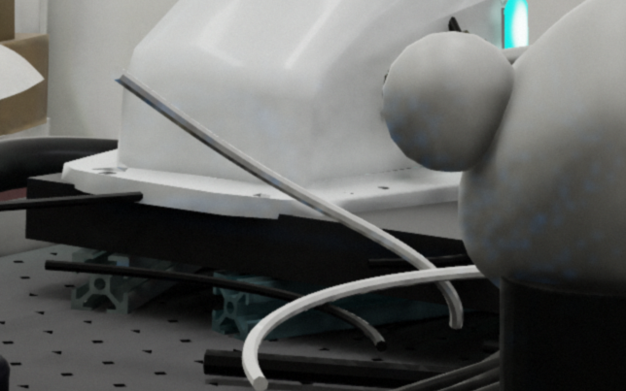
* **the white rounded bulb at (x=572, y=155) camera range:** 30.0 inches
* **point (x=415, y=236) camera range:** 41.0 inches
* **point (x=44, y=116) camera range:** 97.8 inches
